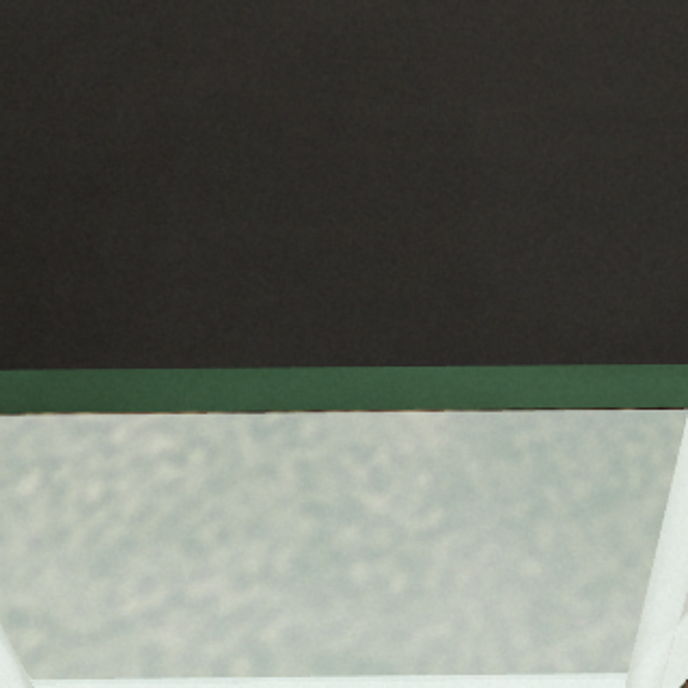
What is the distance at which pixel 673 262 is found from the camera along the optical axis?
0.066 metres

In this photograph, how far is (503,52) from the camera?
0.261 feet

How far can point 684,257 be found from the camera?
0.216ft

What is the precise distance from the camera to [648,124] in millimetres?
74

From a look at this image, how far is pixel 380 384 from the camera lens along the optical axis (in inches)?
2.48

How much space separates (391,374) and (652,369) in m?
0.013

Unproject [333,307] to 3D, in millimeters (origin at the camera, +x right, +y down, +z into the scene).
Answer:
(-1, -2, 65)

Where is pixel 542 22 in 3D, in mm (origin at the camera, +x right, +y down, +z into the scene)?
(13, -21, 82)

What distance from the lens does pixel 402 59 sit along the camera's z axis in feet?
0.261

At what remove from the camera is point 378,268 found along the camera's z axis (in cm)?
6.7

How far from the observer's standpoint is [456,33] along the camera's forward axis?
8.1cm

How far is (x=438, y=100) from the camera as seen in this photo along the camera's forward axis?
76 millimetres

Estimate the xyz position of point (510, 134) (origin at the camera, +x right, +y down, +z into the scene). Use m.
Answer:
(0.010, -0.013, 0.074)
